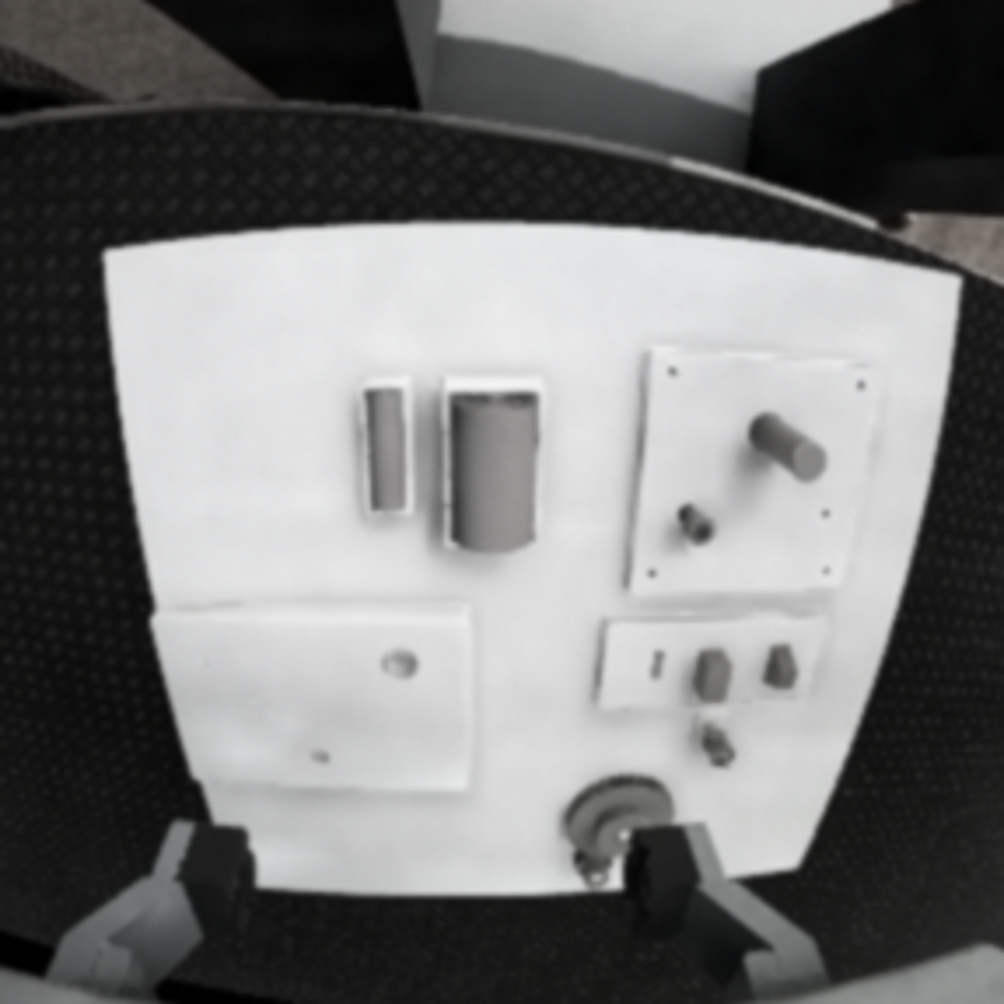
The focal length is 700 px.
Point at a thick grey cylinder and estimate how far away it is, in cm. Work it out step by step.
Location: (498, 522)
Opposite edges: (495, 391), (495, 551)
Size in the image = 551 − 391 = 160 px
True size ≈ 6.2 cm
Distance from the camera = focal length × true size / size in the image = 700 × 6.2 / 160 = 27.1 cm
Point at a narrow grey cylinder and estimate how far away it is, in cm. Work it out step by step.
Location: (390, 432)
Opposite edges: (386, 389), (386, 514)
Size in the image = 514 − 389 = 125 px
True size ≈ 5.1 cm
Distance from the camera = focal length × true size / size in the image = 700 × 5.1 / 125 = 28.6 cm
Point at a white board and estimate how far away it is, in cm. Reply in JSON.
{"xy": [260, 355], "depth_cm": 27.2}
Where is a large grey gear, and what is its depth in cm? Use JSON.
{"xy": [613, 806], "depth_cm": 36.2}
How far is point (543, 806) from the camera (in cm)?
37.5
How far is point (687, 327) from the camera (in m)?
0.266
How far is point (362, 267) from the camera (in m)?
0.258
